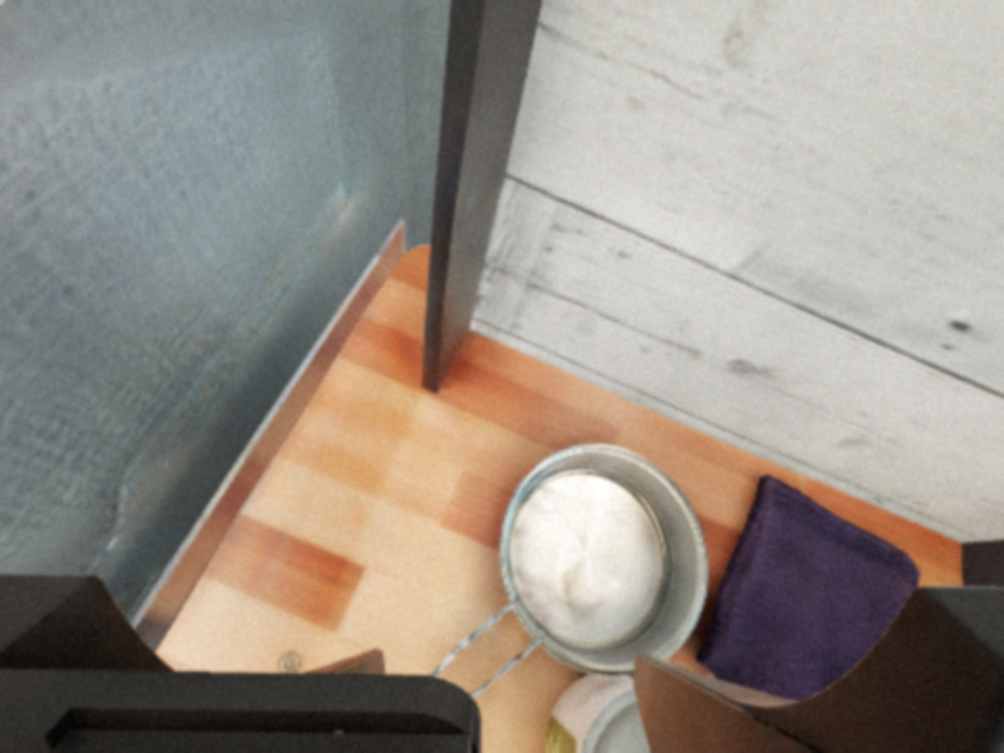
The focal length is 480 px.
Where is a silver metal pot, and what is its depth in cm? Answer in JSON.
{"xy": [578, 519], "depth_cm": 25.2}
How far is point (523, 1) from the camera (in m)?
0.11
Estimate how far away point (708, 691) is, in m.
0.10
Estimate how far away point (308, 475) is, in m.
0.24
